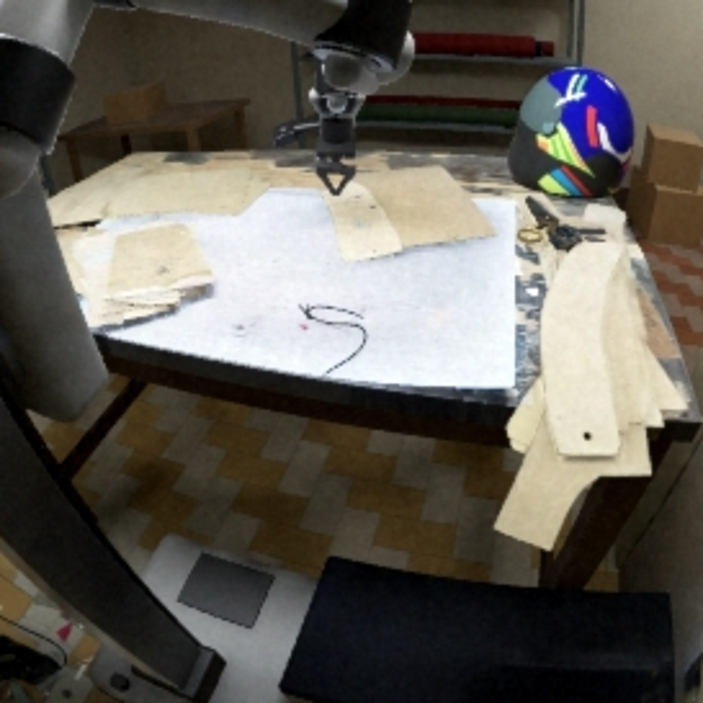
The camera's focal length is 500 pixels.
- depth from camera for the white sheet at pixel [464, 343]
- 58.9 centimetres
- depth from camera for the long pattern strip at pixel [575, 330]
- 57.0 centimetres
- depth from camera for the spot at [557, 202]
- 95.5 centimetres
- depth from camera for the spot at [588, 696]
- 61.6 centimetres
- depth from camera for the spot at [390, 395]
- 56.4 centimetres
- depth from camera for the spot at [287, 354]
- 61.9 centimetres
